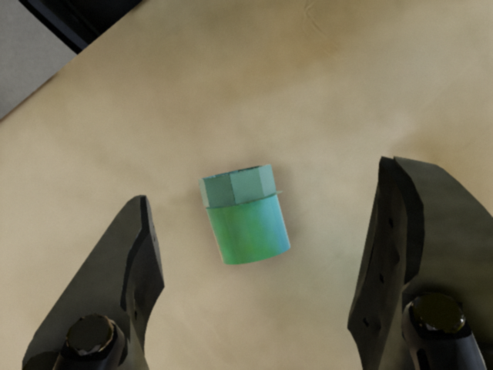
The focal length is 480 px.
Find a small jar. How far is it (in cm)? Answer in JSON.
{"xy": [253, 236], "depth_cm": 16.9}
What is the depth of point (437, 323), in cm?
7.3
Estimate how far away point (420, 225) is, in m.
0.082
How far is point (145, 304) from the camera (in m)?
0.113
